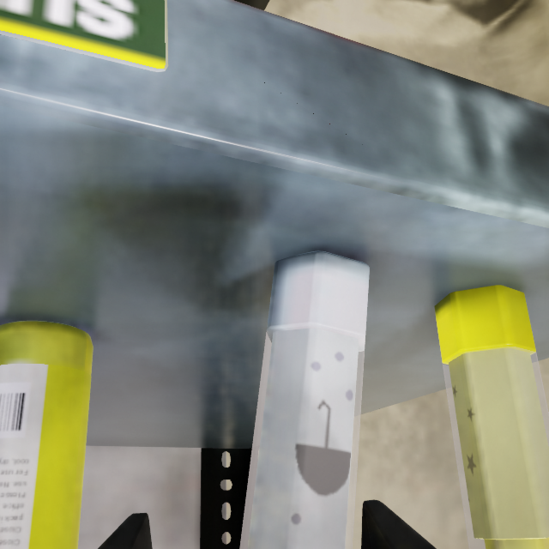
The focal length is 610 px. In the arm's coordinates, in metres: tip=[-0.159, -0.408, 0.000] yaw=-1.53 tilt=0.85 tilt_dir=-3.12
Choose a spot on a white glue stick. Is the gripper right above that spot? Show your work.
White glue stick: at (341, 280)
Going straight down, the gripper lands at: (250, 256)
Gap right in the image ≈ 0.019 m
Gap up in the image ≈ 0.002 m
Image right, in the arm's axes = (cos(yaw), sin(yaw)) = (cos(-1.53), sin(-1.53)) = (0.041, -0.999)
Image up, in the arm's axes = (-sin(yaw), cos(yaw)) = (0.999, 0.041)
Move = gap right × image right + gap up × image up = 0.019 × (0.041, -0.999) + 0.002 × (0.999, 0.041) = (0.003, -0.019) m
New position = tip + move = (-0.159, -0.408) + (0.003, -0.019) = (-0.156, -0.427) m
Distance to move = √(0.003² + (-0.019)²) = 0.019 m
Lined up (within 0.02 m)? 0.019 < 0.02, so yes
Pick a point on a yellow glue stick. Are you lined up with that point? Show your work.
Yellow glue stick: at (455, 322)
Going straight down, the gripper lands at: (250, 256)
Gap right in the image ≈ 0.052 m
Gap up in the image ≈ -0.025 m
Image right, in the arm's axes = (cos(yaw), sin(yaw)) = (cos(-1.53), sin(-1.53)) = (0.041, -0.999)
Image up, in the arm's axes = (-sin(yaw), cos(yaw)) = (0.999, 0.041)
Move = gap right × image right + gap up × image up = 0.052 × (0.041, -0.999) + (-0.025) × (0.999, 0.041) = (-0.023, -0.053) m
New position = tip + move = (-0.159, -0.408) + (-0.023, -0.053) = (-0.182, -0.461) m
Distance to move = √((-0.023)² + (-0.053)²) = 0.058 m
Lined up (within 0.02 m)? 0.058 ≥ 0.02, so no
